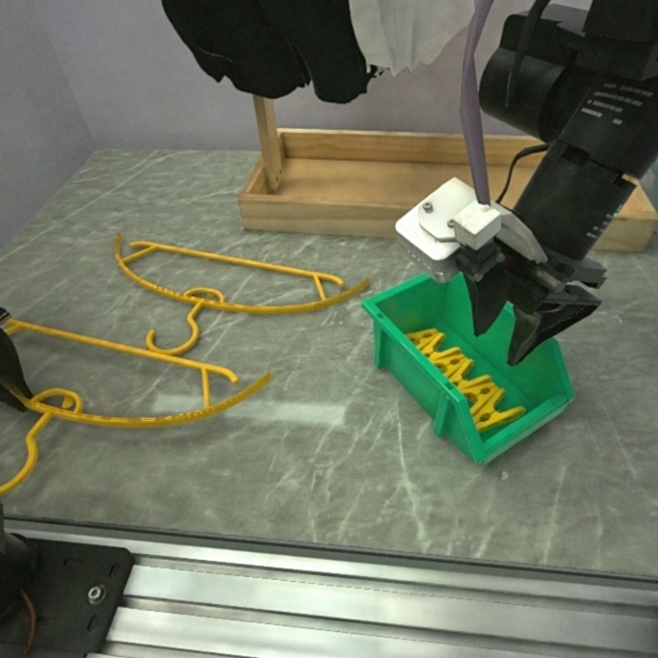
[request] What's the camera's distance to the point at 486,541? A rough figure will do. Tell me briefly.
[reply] Somewhere near 0.37 metres.
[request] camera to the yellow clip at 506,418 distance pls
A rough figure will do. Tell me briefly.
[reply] Close to 0.43 metres.
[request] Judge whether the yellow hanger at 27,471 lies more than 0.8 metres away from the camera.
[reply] nope
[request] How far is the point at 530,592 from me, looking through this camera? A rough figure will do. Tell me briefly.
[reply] It's roughly 0.34 metres from the lens.
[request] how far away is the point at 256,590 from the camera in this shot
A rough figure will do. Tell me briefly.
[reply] Maybe 0.35 metres.
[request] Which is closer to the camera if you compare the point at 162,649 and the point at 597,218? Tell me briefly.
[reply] That would be the point at 597,218.
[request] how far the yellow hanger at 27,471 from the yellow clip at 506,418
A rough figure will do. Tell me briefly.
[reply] Straight line: 0.44 metres.
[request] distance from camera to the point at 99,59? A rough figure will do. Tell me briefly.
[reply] Roughly 0.79 metres from the viewpoint.
